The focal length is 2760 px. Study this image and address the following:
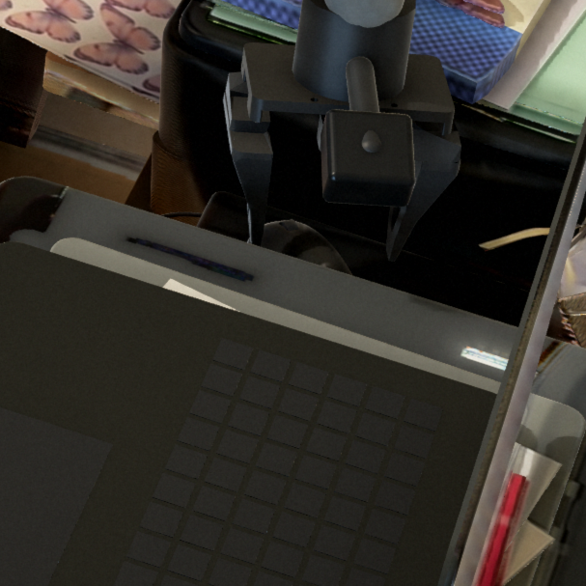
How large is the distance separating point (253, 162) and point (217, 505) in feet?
0.762

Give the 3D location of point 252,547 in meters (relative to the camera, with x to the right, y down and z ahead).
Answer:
(-0.017, 0.110, 1.188)

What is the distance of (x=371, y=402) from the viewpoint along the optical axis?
4.145 feet

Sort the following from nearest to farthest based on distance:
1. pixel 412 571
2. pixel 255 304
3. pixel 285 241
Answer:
pixel 412 571, pixel 255 304, pixel 285 241

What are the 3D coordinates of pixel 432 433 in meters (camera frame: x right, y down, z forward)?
(0.063, 0.064, 1.254)

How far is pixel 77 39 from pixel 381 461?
49.9 centimetres

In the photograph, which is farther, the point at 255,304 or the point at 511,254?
the point at 511,254

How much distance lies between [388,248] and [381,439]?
0.217 meters

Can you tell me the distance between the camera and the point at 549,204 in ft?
4.835

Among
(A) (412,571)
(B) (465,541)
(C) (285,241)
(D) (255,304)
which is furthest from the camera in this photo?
(C) (285,241)

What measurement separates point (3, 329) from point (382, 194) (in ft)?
0.626

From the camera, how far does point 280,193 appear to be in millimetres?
1544

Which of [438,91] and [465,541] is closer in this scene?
[465,541]

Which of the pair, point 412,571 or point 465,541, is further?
point 412,571

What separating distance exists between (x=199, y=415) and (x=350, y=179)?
14.0cm

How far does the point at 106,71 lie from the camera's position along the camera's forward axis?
1.638 metres

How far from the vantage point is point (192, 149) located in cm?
154.3

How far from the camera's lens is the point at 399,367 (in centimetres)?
128.3

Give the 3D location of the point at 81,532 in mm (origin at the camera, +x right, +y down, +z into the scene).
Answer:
(-90, 102, 1181)

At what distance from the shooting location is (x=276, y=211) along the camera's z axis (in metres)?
1.526

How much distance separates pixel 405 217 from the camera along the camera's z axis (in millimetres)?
1412

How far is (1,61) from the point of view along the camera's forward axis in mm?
2736

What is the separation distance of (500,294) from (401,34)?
0.663ft
